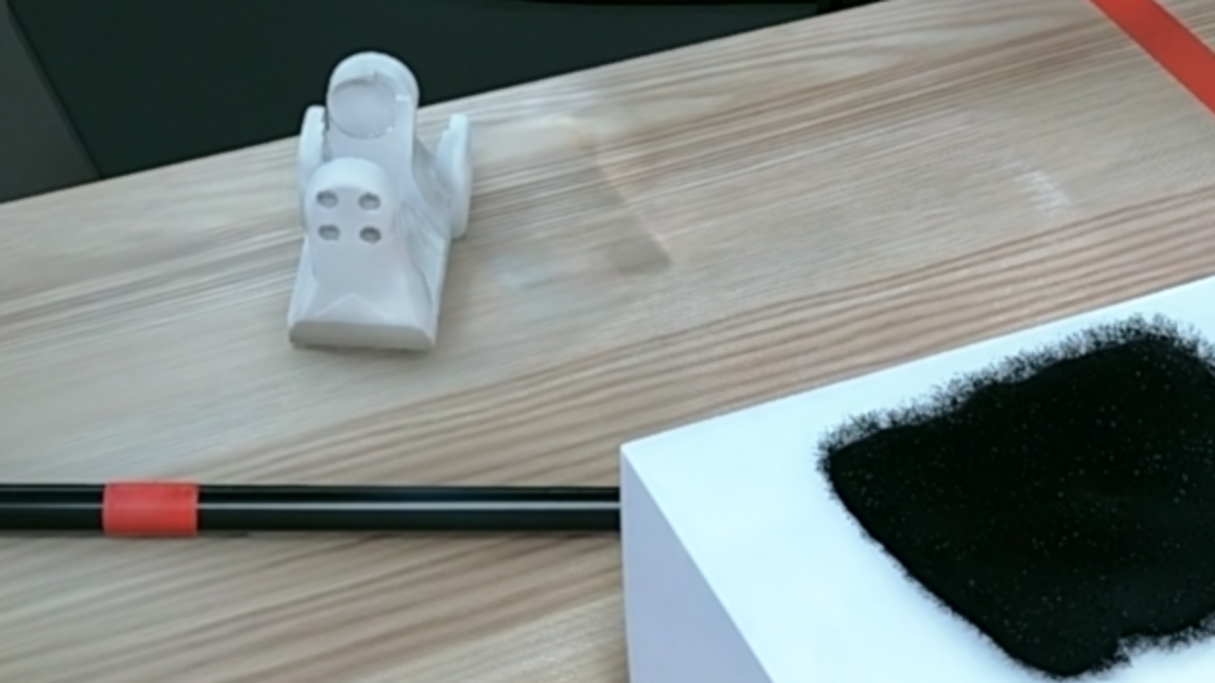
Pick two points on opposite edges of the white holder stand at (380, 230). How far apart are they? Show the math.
True size ≈ 7.2 cm
Edges: (374, 345), (391, 58)
Apparent size = √((391 - 374)² + (345 - 58)²) = 288 px
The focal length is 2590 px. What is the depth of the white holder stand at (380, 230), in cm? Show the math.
Distance from the camera = focal length × true size / apparent size = 2590 × 7.2 / 288 = 64.8 cm
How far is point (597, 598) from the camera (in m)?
0.605
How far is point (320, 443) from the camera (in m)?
0.637
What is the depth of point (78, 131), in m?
1.100
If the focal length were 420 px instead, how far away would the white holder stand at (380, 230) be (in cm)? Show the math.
Distance from the camera = focal length × true size / apparent size = 420 × 7.2 / 288 = 10.5 cm
